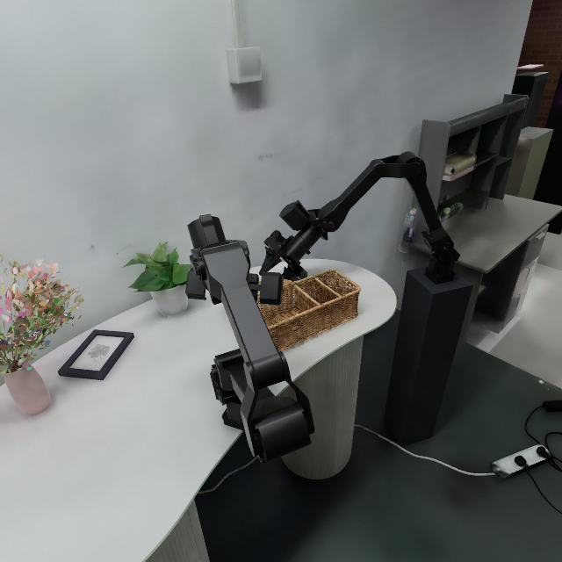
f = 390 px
Operator: Is the white power strip near x=531, y=457 out past 200 cm from the camera?
Robot: no
Operator: Please compute the straight-line distance between the pink vase near x=29, y=384 and the green plant near x=166, y=298.
Robot: 37.1 cm
Operator: I'm trying to figure out how much farther back the green plant near x=166, y=298 is than the pink vase near x=29, y=384. Any idea?
Robot: 26.6 cm
